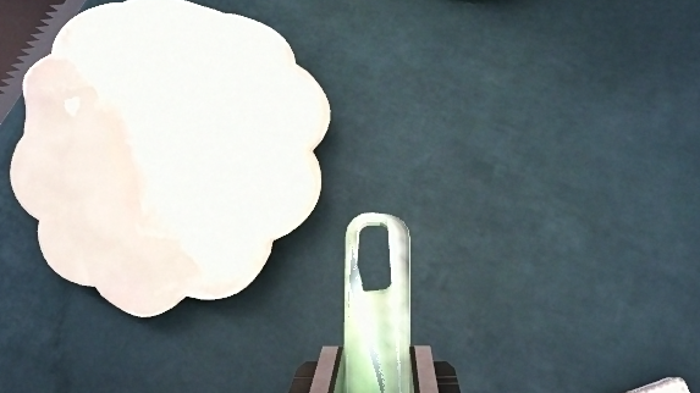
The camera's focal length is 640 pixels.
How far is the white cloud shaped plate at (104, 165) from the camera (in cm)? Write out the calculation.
Real size ≈ 16.5 cm
Edge pixels: (144, 317), (191, 2)
Size in pixels = √((191 - 144)² + (317 - 2)²) = 318 px
Depth = focal length · real size / size in pixels = 640 · 16.5 / 318 = 33.2 cm
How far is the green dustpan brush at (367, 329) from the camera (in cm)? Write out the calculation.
Real size ≈ 2.1 cm
Edge pixels: (344, 329), (409, 329)
Size in pixels = 409 - 344 = 65 px
Depth = focal length · real size / size in pixels = 640 · 2.1 / 65 = 20.7 cm
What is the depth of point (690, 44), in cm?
37.2
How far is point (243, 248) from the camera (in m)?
0.306
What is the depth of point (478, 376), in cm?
31.4
